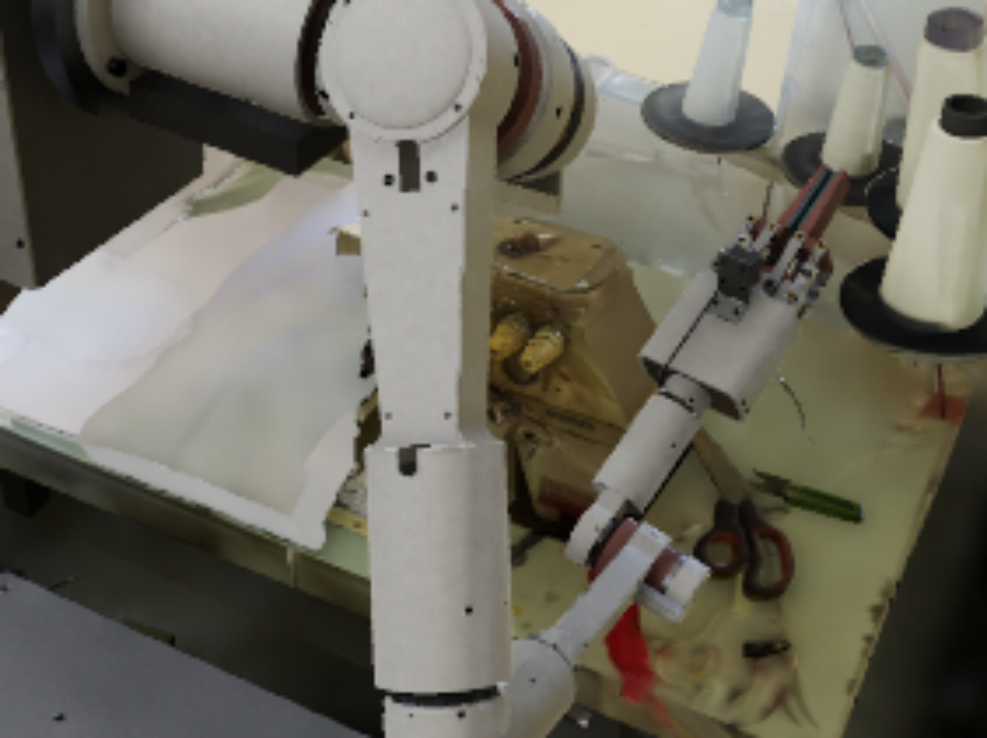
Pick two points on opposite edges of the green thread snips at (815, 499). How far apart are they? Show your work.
Physical size ≈ 9.5 cm
Endpoints: (763, 482), (863, 516)
Apparent size = √((863 − 763)² + (516 − 482)²) = 106 px
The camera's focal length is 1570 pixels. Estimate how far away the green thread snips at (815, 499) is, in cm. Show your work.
Distance = focal length × physical size / apparent size = 1570 × 9.5 / 106 = 140.7 cm
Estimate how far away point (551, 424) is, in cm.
130.6
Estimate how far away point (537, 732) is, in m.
0.88
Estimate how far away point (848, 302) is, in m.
1.19
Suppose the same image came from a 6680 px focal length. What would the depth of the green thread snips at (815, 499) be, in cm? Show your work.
Distance = focal length × physical size / apparent size = 6680 × 9.5 / 106 = 598.7 cm
